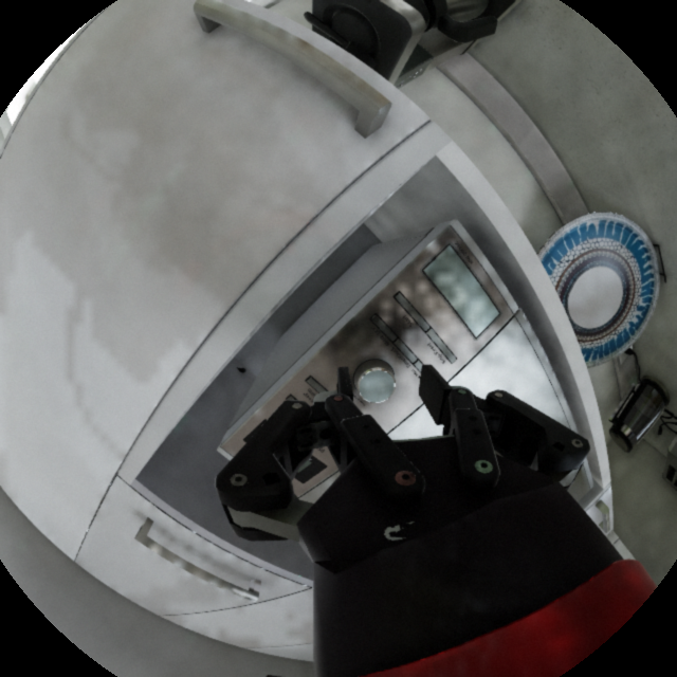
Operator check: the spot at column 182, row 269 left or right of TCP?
left
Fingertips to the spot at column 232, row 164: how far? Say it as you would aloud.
one hundred sixty-four millimetres
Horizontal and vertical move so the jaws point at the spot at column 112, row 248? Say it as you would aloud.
left by one hundred ninety-one millimetres and up by ninety-three millimetres
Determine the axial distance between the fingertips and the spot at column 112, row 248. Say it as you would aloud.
nine millimetres
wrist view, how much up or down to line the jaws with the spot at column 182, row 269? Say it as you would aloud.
up by seventy-one millimetres
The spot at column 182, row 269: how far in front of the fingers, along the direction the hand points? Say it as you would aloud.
nine millimetres
